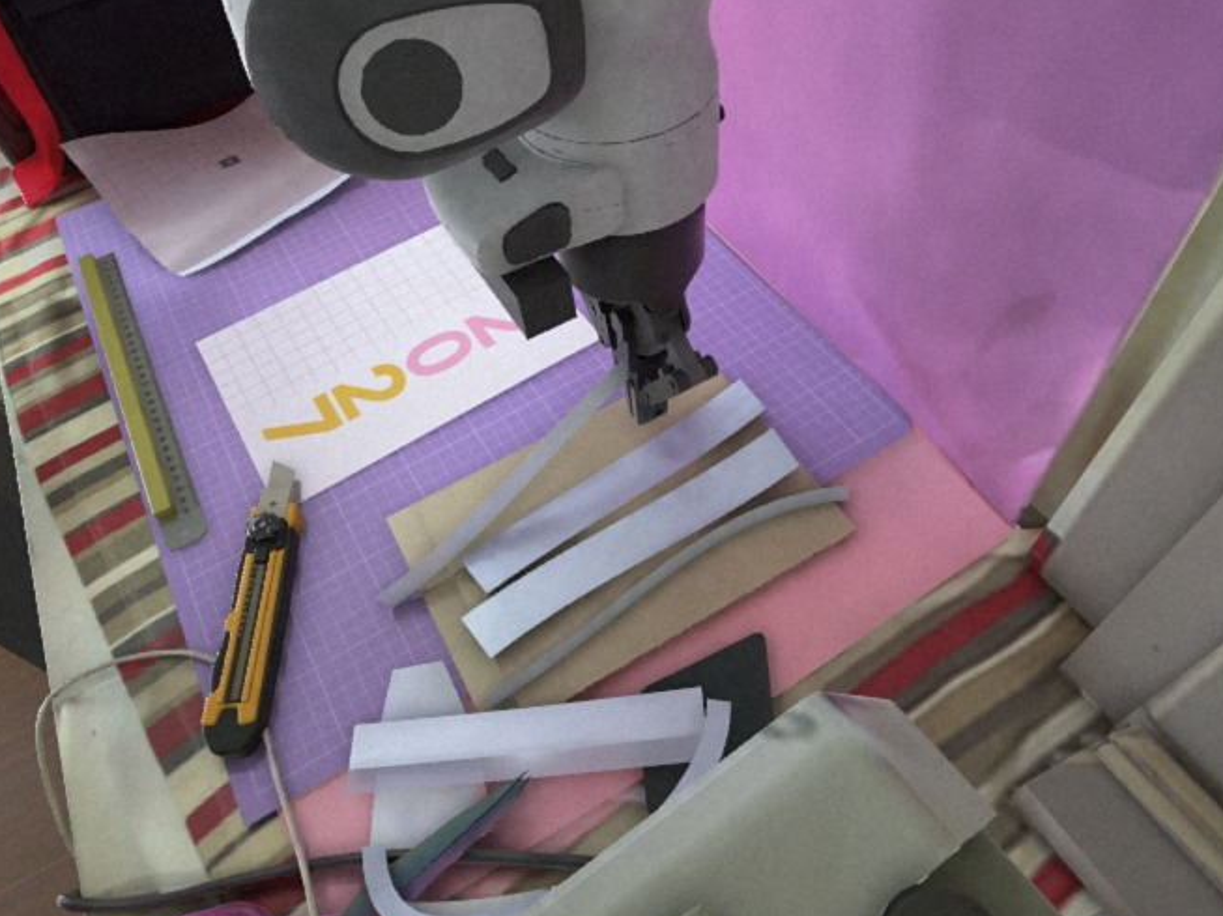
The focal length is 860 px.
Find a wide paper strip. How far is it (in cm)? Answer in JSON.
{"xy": [662, 724], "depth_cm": 42.8}
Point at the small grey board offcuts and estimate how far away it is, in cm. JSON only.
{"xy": [1134, 879], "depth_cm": 37.0}
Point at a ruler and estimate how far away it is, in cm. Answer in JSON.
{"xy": [172, 500], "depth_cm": 56.0}
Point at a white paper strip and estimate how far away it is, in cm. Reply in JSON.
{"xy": [588, 408], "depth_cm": 50.1}
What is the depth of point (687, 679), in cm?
46.0
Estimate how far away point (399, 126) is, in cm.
28.3
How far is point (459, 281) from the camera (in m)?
0.656
